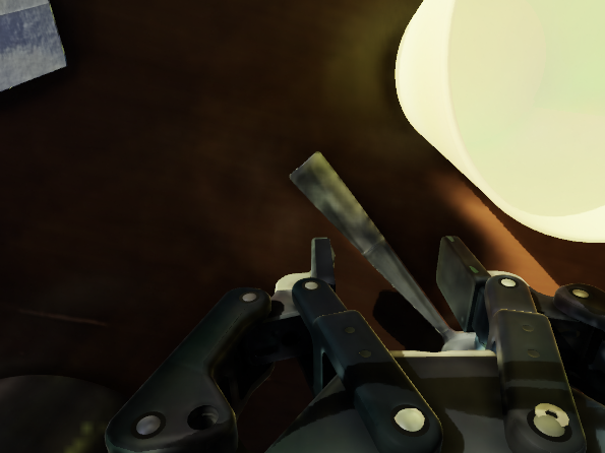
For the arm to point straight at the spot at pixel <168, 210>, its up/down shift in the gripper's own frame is 1.8 cm up.
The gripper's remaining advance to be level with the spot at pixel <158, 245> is 0.5 cm.
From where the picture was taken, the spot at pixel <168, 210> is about 17.0 cm away.
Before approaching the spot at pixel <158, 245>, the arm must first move 9.5 cm left and 0.3 cm up.
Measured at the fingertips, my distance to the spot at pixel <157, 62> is 11.3 cm.
